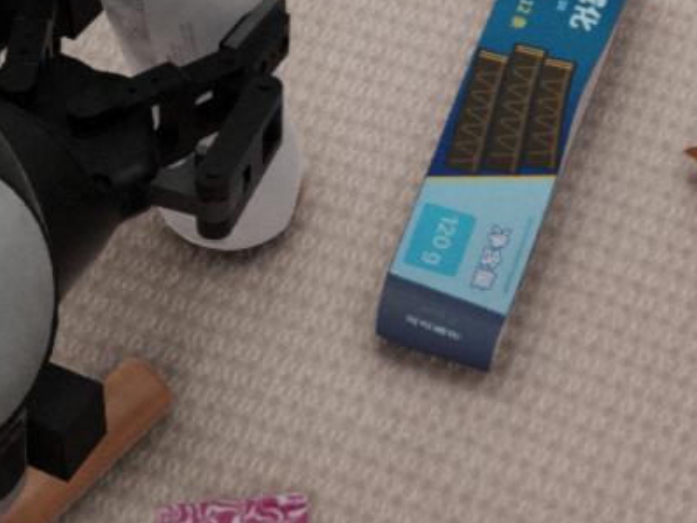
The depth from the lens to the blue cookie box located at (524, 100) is 32 inches.
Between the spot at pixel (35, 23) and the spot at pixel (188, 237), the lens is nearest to the spot at pixel (35, 23).
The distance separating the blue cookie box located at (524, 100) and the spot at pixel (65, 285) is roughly 10 inches.
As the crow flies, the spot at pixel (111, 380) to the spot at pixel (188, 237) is 3 inches.
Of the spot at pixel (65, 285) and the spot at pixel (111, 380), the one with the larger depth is the spot at pixel (111, 380).
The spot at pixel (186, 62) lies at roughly 29 inches from the camera.
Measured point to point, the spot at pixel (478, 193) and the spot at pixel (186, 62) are 5 inches apart.
